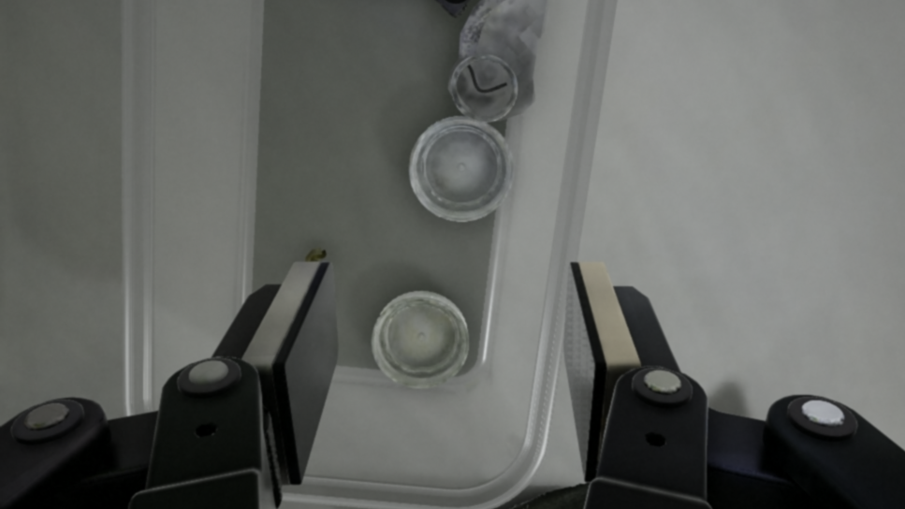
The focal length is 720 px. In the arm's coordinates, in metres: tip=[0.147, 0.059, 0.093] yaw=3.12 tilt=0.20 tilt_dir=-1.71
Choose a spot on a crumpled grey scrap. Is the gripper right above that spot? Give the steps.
Crumpled grey scrap: at (502, 75)
Spot straight below the gripper: (454, 213)
Gap right in the image ≈ 0.014 m
Gap up in the image ≈ 0.042 m
Image right, in the arm's axes = (cos(yaw), sin(yaw)) = (cos(3.12), sin(3.12)) = (-1.000, 0.022)
Image up, in the arm's axes = (-sin(yaw), cos(yaw)) = (-0.022, -1.000)
Move = gap right × image right + gap up × image up = 0.014 × (-1.000, 0.022) + 0.042 × (-0.022, -1.000) = (-0.015, -0.042) m
Target = tip + move = (0.147, 0.059) + (-0.015, -0.042) = (0.132, 0.017) m
Length of the move = √((-0.015)² + (-0.042)²) = 0.045 m
Lined up (within 0.02 m)? 0.045 ≥ 0.02, so no
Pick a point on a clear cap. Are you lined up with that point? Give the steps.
Clear cap: at (423, 324)
Spot straight below the gripper: (454, 213)
Gap right in the image ≈ -0.011 m
Gap up in the image ≈ -0.038 m
Image right, in the arm's axes = (cos(yaw), sin(yaw)) = (cos(3.12), sin(3.12)) = (-1.000, 0.022)
Image up, in the arm's axes = (-sin(yaw), cos(yaw)) = (-0.022, -1.000)
Move = gap right × image right + gap up × image up = -0.011 × (-1.000, 0.022) + (-0.038) × (-0.022, -1.000) = (0.012, 0.038) m
Target = tip + move = (0.147, 0.059) + (0.012, 0.038) = (0.159, 0.097) m
Length of the move = √(0.012² + 0.038²) = 0.040 m
Lined up (within 0.02 m)? 0.040 ≥ 0.02, so no
